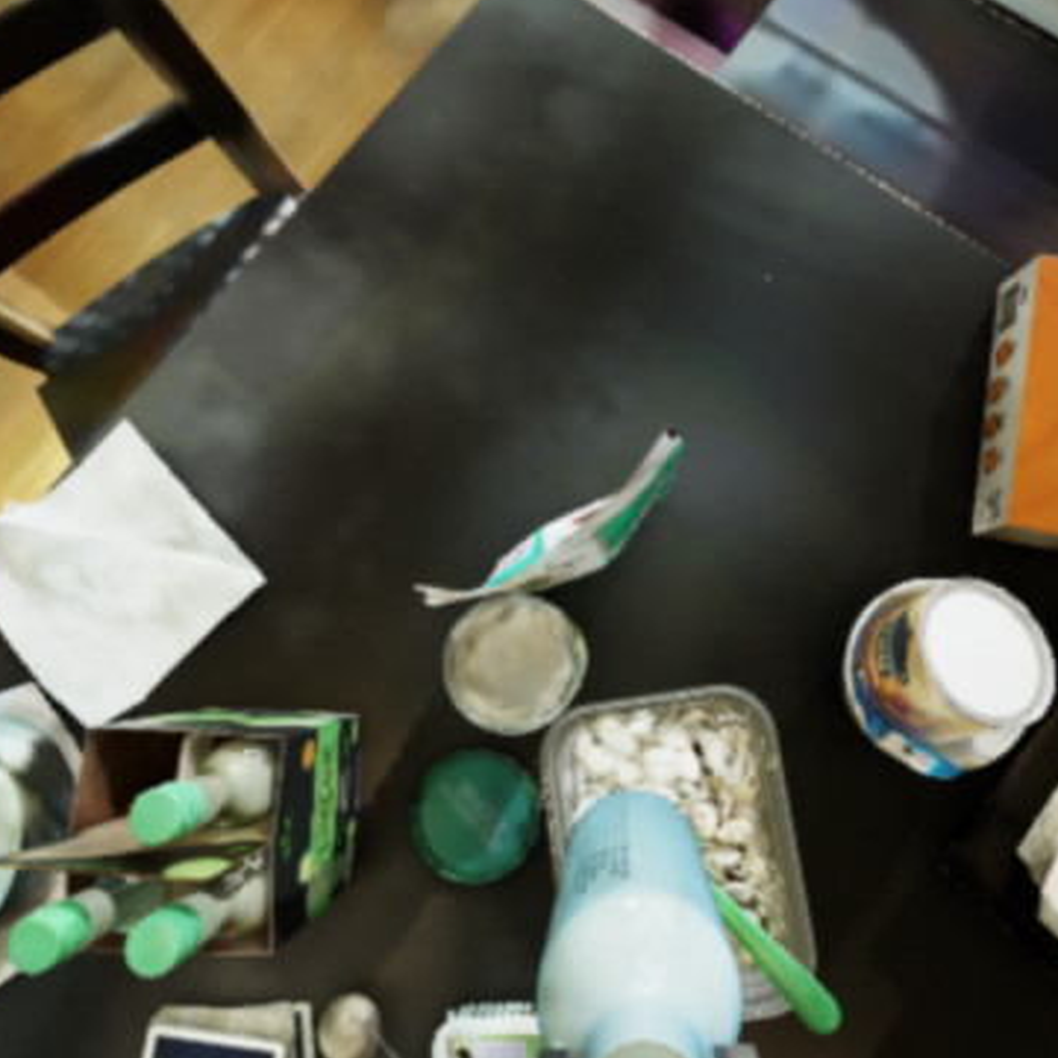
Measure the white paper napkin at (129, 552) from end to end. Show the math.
Real size ≈ 16.2 cm
Edge pixels: (16, 652), (193, 497)
Size in the image = √((193 - 16)² + (652 - 497)²) = 235 px
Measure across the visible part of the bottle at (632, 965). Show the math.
Real size ≈ 4.4 cm
Edge pixels: (541, 963), (737, 968)
Size in the image = √((737 - 541)² + (968 - 963)²) = 196 px
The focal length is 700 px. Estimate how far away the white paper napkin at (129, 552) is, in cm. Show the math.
Depth = focal length × real size / size in the image = 700 × 16.2 / 235 = 48.3 cm
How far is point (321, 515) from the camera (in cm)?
51.6
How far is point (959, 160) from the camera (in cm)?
85.4
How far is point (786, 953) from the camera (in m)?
0.40
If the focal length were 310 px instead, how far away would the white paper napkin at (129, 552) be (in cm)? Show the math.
Depth = focal length × real size / size in the image = 310 × 16.2 / 235 = 21.4 cm
